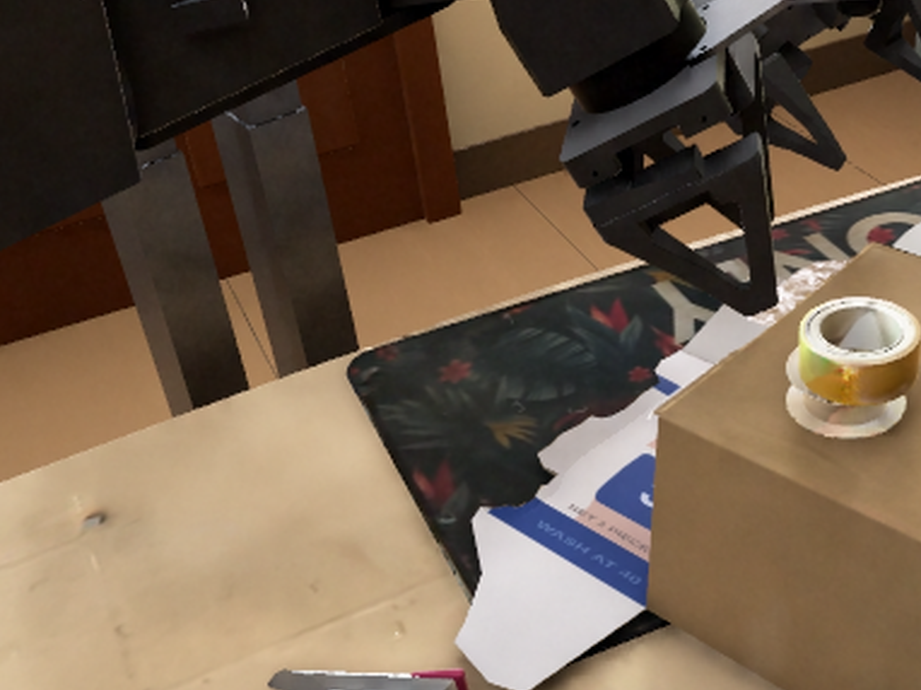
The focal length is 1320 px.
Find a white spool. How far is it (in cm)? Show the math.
Pixel: (886, 416)
Opposite edges: (793, 385), (889, 428)
Size in the image = √((889 − 793)² + (428 − 385)²) = 105 px
True size ≈ 4.7 cm
Depth = focal length × true size / size in the image = 1320 × 4.7 / 105 = 59.1 cm
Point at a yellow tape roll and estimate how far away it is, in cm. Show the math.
Pixel: (816, 365)
Opposite edges: (798, 351), (920, 351)
Size in the image = 920 − 798 = 122 px
True size ≈ 5.1 cm
Depth = focal length × true size / size in the image = 1320 × 5.1 / 122 = 55.2 cm
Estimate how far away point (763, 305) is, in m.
0.53
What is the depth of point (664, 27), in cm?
46.4
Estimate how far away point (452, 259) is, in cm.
245.9
